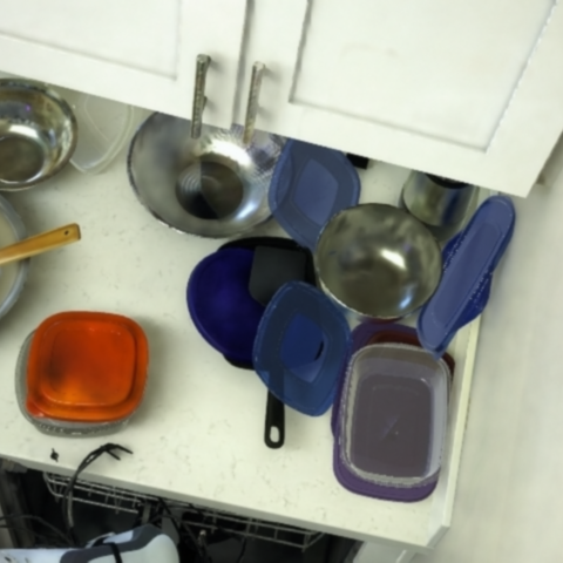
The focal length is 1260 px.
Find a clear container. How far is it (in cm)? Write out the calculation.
Pixel: (414, 398)
Edges: (341, 411), (451, 418)
Apparent span = √((451 − 341)² + (418 − 411)²) = 110 px
Real span ≈ 15.9 cm
Distance = focal length × real span / apparent span = 1260 × 15.9 / 110 = 182.1 cm
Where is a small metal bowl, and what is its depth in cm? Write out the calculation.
Pixel: (365, 285)
Edges: (320, 281), (437, 242)
Apparent span = √((437 − 320)² + (281 − 242)²) = 123 px
Real span ≈ 19.2 cm
Distance = focal length × real span / apparent span = 1260 × 19.2 / 123 = 196.7 cm
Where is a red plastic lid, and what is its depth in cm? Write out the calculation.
Pixel: (80, 354)
Edges: (28, 363), (147, 370)
Apparent span = √((147 − 28)² + (370 − 363)²) = 119 px
Real span ≈ 16.4 cm
Distance = focal length × real span / apparent span = 1260 × 16.4 / 119 = 173.6 cm
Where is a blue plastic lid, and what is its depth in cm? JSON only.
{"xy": [292, 370], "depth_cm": 182.8}
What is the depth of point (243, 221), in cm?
198.1
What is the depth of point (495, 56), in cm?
134.5
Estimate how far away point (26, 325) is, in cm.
186.1
